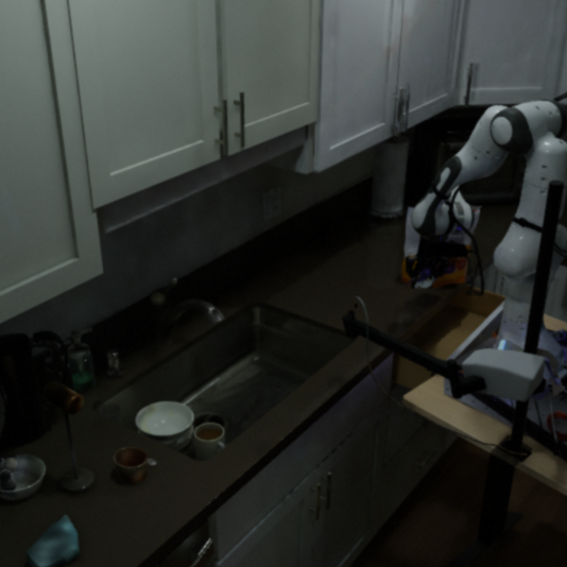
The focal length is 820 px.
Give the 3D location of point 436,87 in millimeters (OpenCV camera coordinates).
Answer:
(542, -689, 2906)

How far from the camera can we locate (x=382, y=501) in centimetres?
275.0

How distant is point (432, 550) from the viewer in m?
2.871

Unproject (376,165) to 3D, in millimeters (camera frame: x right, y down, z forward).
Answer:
(357, -453, 3156)

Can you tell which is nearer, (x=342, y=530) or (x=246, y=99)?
(x=246, y=99)

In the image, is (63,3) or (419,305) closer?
(63,3)

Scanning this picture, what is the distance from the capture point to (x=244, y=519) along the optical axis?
6.463 ft

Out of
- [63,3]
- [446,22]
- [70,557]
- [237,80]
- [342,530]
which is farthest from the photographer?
[446,22]

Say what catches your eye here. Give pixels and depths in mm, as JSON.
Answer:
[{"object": "cabinet door", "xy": [367, 58], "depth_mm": 2464}, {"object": "sink door", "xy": [346, 478], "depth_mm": 2441}]

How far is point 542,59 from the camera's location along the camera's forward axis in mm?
3038

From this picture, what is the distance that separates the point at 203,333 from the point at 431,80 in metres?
1.208

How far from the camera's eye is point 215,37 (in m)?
1.886

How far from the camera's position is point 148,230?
2347mm

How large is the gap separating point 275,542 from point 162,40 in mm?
1275

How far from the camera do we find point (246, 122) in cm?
207.5

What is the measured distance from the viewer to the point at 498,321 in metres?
2.672

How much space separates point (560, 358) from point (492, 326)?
0.449 m

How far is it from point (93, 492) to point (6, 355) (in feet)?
1.186
